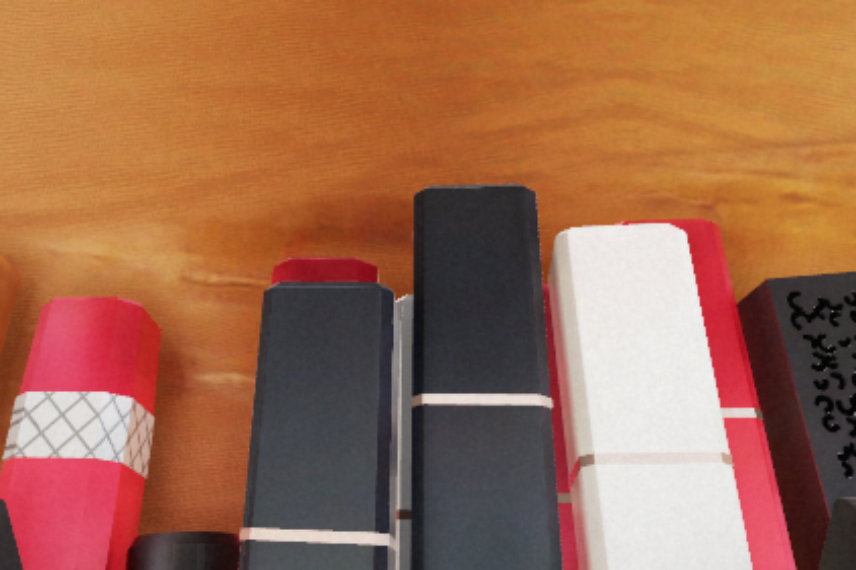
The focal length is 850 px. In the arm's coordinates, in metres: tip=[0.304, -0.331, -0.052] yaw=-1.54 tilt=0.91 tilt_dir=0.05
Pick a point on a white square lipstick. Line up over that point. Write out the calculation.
White square lipstick: at (639, 420)
Where the gripper would land: (410, 551)
Offset right in the picture ≈ 0.034 m
Offset up in the picture ≈ 0.017 m
Picture right, in the arm's axes = (cos(yaw), sin(yaw)) = (cos(-1.54), sin(-1.54)) = (0.031, -1.000)
Picture up, in the arm's axes = (-sin(yaw), cos(yaw)) = (1.000, 0.031)
Move = offset right × picture right + offset up × picture up = 0.034 × (0.031, -1.000) + 0.017 × (1.000, 0.031) = (0.018, -0.033) m
Goal = tip + move = (0.304, -0.331) + (0.018, -0.033) = (0.322, -0.364) m
Length of the move = √(0.018² + (-0.033)²) = 0.038 m
Already lined up (within 0.02 m)? 0.038 ≥ 0.02, so no
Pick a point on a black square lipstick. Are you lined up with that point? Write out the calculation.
Black square lipstick: at (500, 435)
Where the gripper would land: (410, 551)
Offset right in the picture ≈ 0.013 m
Offset up in the picture ≈ 0.016 m
Picture right, in the arm's axes = (cos(yaw), sin(yaw)) = (cos(-1.54), sin(-1.54)) = (0.031, -1.000)
Picture up, in the arm's axes = (-sin(yaw), cos(yaw)) = (1.000, 0.031)
Move = offset right × picture right + offset up × picture up = 0.013 × (0.031, -1.000) + 0.016 × (1.000, 0.031) = (0.016, -0.013) m
Goal = tip + move = (0.304, -0.331) + (0.016, -0.013) = (0.320, -0.344) m
Length of the move = √(0.016² + (-0.013)²) = 0.021 m
Lined up (within 0.02 m)? 0.021 ≥ 0.02, so no
